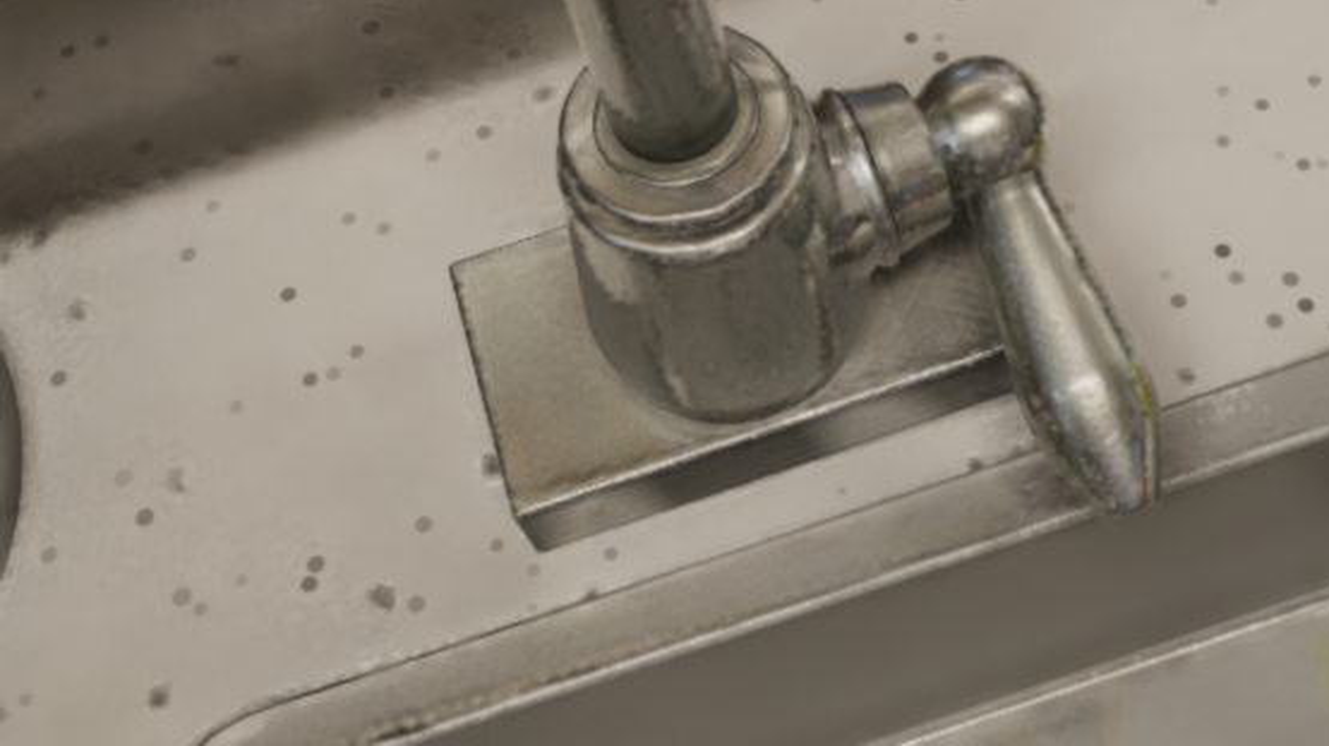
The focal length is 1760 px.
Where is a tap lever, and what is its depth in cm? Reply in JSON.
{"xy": [1095, 387], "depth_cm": 26.3}
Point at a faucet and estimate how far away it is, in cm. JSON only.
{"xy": [641, 3], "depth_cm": 21.1}
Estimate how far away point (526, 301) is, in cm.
30.3
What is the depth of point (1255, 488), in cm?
29.9
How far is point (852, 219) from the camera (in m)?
0.26
